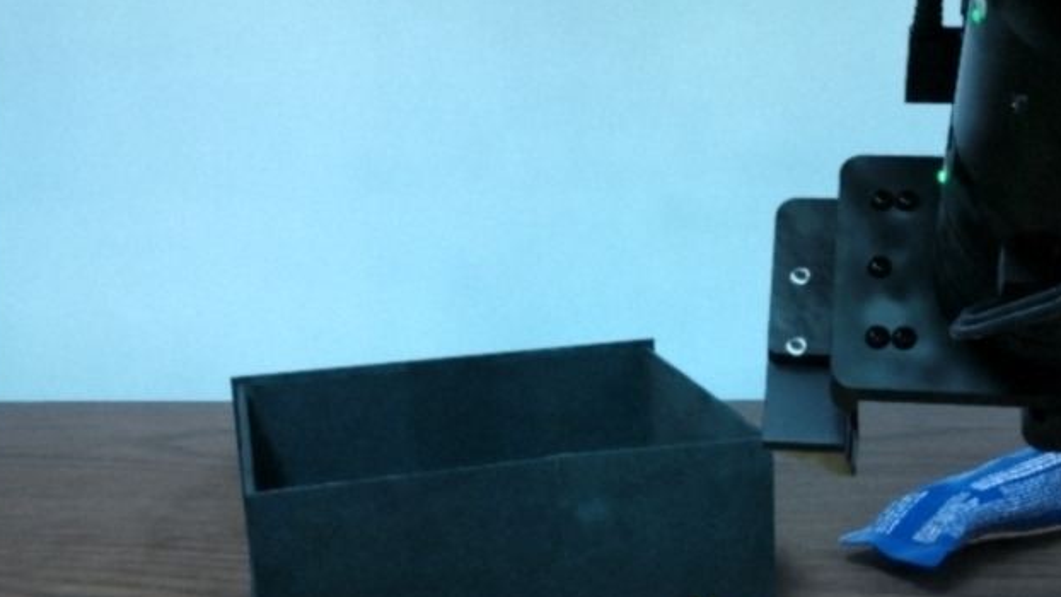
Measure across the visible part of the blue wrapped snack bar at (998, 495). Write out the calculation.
Real size ≈ 3.3 cm
Endpoints: (989, 462), (1011, 536)
Size in the image = √((1011 − 989)² + (536 − 462)²) = 77 px
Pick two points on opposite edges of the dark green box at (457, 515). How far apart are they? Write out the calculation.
Real size ≈ 19.6 cm
Endpoints: (247, 535), (774, 487)
Size in the image = √((774 − 247)² + (535 − 487)²) = 529 px
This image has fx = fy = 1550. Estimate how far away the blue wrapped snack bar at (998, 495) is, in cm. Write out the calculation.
Distance from the camera = focal length × real size / size in the image = 1550 × 3.3 / 77 = 66.4 cm
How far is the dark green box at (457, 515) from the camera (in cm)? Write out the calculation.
Distance from the camera = focal length × real size / size in the image = 1550 × 19.6 / 529 = 57.4 cm
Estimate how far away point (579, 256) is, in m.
0.980
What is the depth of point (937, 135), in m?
0.928
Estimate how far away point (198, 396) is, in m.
1.043
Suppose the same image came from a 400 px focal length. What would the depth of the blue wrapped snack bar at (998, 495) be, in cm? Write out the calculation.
Distance from the camera = focal length × real size / size in the image = 400 × 3.3 / 77 = 17.1 cm
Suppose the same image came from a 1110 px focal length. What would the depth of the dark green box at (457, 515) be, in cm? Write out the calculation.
Distance from the camera = focal length × real size / size in the image = 1110 × 19.6 / 529 = 41.1 cm
